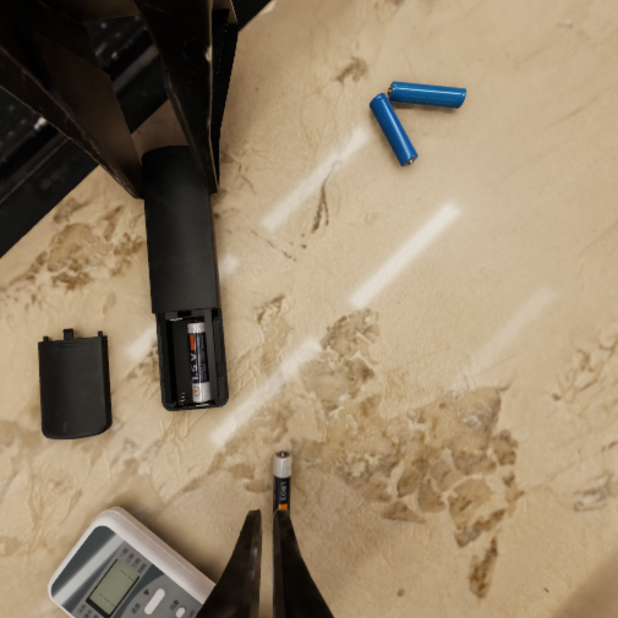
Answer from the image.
the black remote control at 171,207 separation from fingertips: 16.7 centimeters.
wrist cam up-down from the gripper axis to the battery at 278,471: 0.7 centimeters up.
the blue battery at 417,96 sideways distance from gripper: 8.6 centimeters to the right.
fingertip approach distance the blue battery at 417,96: 4.3 centimeters.
lateral correction for the battery at 278,471: 0.4 centimeters to the right.
the blue battery at 417,96 up/down offset (gripper frame): 22.1 centimeters up.
